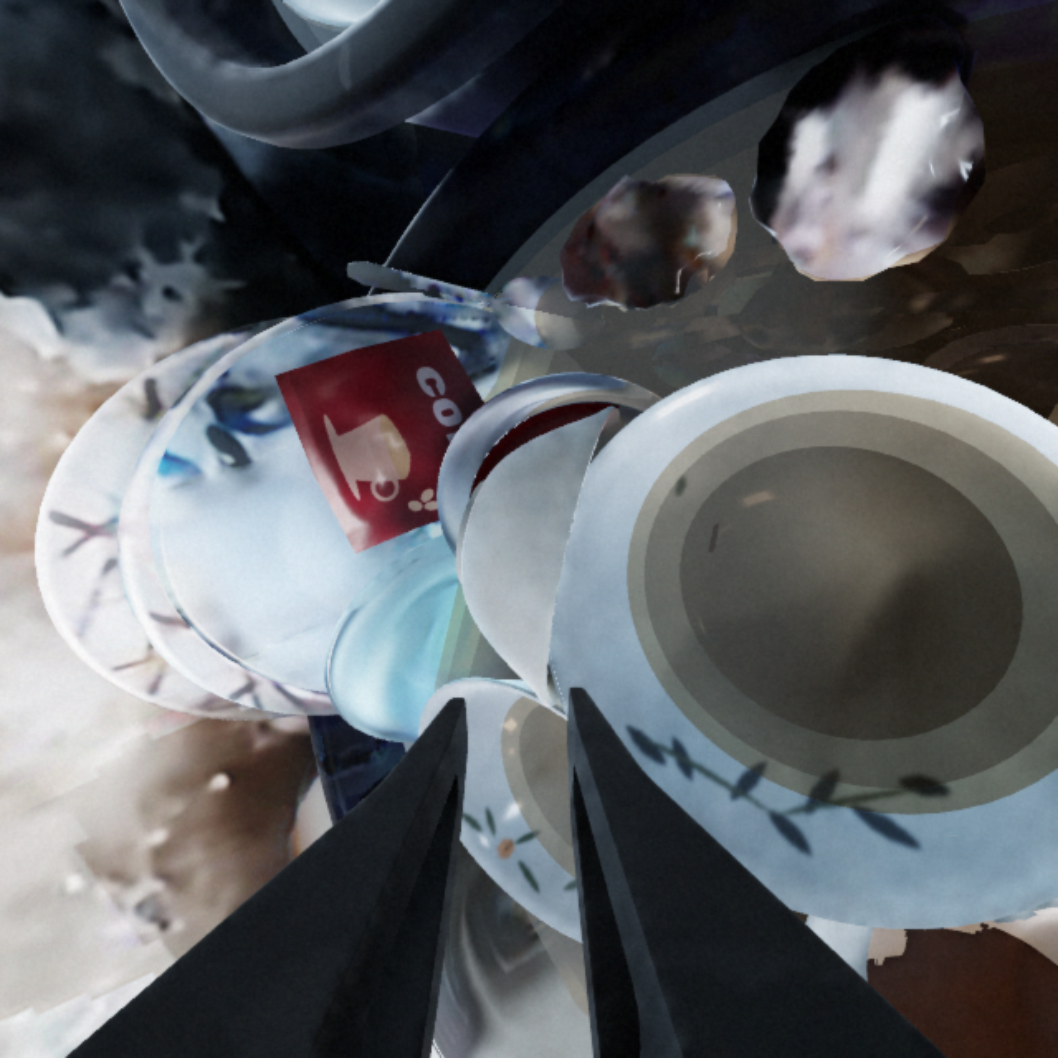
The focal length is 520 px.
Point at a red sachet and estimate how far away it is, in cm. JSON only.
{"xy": [400, 400], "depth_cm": 20.0}
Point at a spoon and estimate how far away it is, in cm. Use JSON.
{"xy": [518, 308], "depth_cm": 20.1}
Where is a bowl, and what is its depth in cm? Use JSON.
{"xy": [519, 567], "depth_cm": 14.1}
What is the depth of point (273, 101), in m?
0.171
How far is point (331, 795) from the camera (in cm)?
32.8
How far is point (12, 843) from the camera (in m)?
0.260
